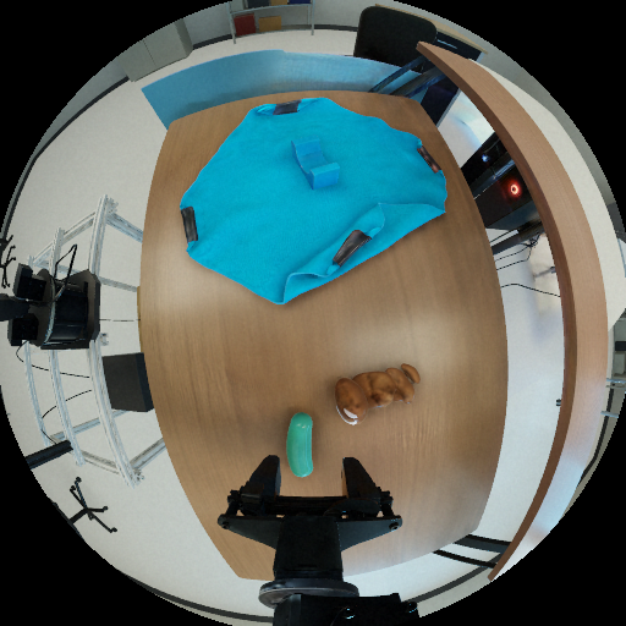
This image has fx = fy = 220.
Q: Estimate how far from the lens the surface at [408, 396] is. I need it in inches. Just the number.
A: 7.1
Q: Estimate depth: the blue block at [312, 160]. I need it in inches. Just the number.
A: 8.2
Q: Please tell me whether the blue cloth at [289, 235] or the green toy cucumber at [303, 456] is farther from the camera.
A: blue cloth
